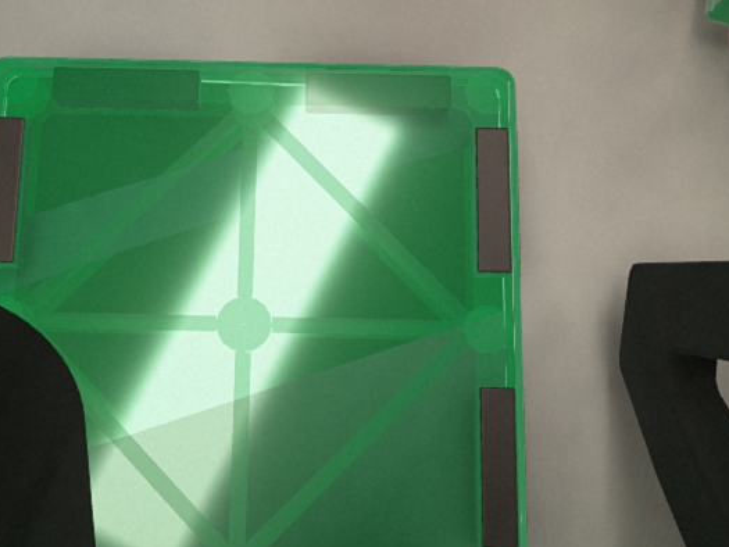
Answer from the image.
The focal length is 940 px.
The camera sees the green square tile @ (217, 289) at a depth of twelve centimetres.
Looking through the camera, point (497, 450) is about twelve centimetres away.
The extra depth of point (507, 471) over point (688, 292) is two centimetres.
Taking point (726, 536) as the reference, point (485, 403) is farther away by three centimetres.
